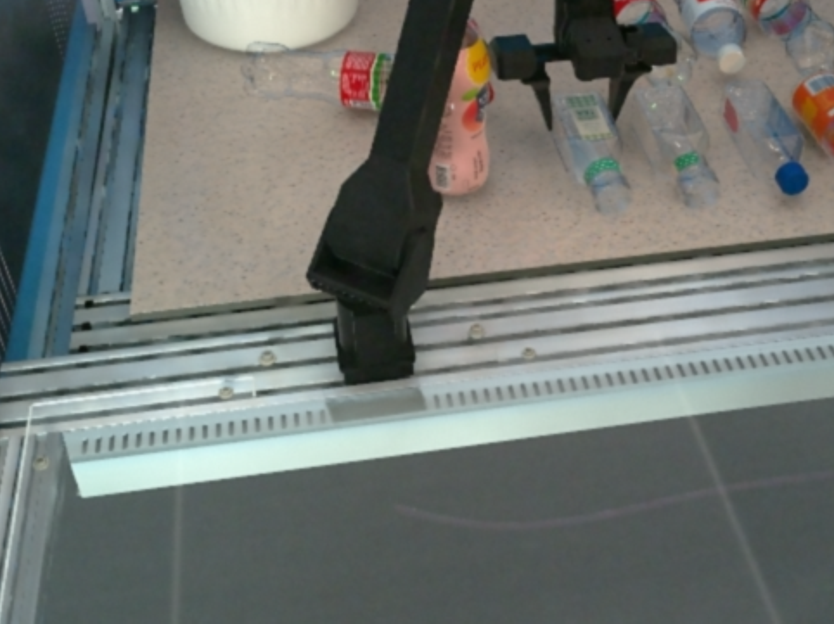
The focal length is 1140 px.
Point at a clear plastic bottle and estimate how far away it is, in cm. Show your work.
Pixel: (762, 116)
Endpoints: (733, 143), (786, 112)
Size in the image = √((786 - 733)² + (143 - 112)²) = 61 px
Real size ≈ 6.3 cm
Depth = focal length × real size / size in the image = 1140 × 6.3 / 61 = 117.7 cm
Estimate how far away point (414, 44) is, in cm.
88.5
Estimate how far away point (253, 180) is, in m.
1.186
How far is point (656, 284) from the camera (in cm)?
109.2
